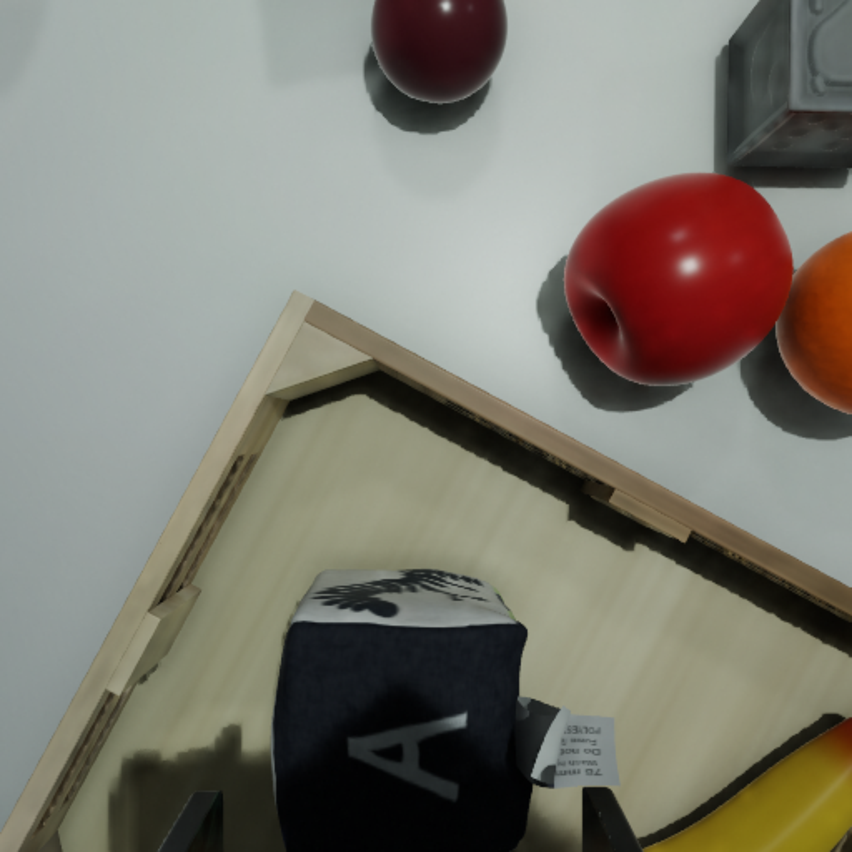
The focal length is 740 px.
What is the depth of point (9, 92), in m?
0.312
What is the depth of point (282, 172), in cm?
31.2
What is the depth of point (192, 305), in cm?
31.1
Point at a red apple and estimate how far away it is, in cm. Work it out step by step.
Position in the image: (654, 293)
Edge pixels: (635, 188), (726, 369)
Size in pixels = sqrt((726 - 635)^2 + (369 - 188)^2) = 203 px
Real size ≈ 7.0 cm
Depth = focal length * real size / size in pixels = 740 * 7.0 / 203 = 25.5 cm
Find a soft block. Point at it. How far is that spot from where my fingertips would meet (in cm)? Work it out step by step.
Where the fingertips would meet: pixel (405, 804), depth ≈ 18.9 cm
Soft block: pixel (405, 724), depth ≈ 22.6 cm
Ahead = object depth - fingertip depth = 22.6 - 18.9 = 3.7 cm
Right of the fingertips ≈ -0.1 cm
Down from the fingertips ≈ -0.6 cm
Total distance = sqrt(ahead^2 + right^2 + down^2) = sqrt(3.7^2 + (-0.1)^2 + (-0.6)^2) = 3.7 cm
